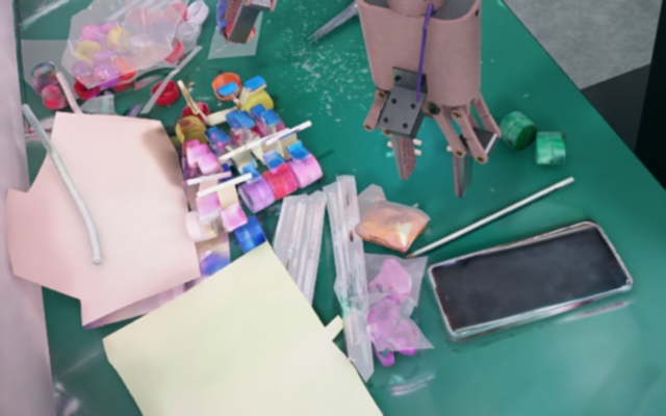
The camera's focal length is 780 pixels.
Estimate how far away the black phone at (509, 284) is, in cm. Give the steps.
Actual size ~ 16.7 cm
Edges: (436, 306), (617, 253)
Size in the image = sqrt((617 - 436)**2 + (306 - 253)**2) = 189 px
Depth = focal length * actual size / size in the image = 780 * 16.7 / 189 = 68.9 cm
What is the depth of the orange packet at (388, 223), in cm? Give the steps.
Actual size ~ 7.3 cm
Edges: (351, 202), (415, 238)
Size in the image = sqrt((415 - 351)**2 + (238 - 202)**2) = 73 px
Depth = focal length * actual size / size in the image = 780 * 7.3 / 73 = 78.0 cm
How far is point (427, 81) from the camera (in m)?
0.573
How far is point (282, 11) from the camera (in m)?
1.012
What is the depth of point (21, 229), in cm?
75.4
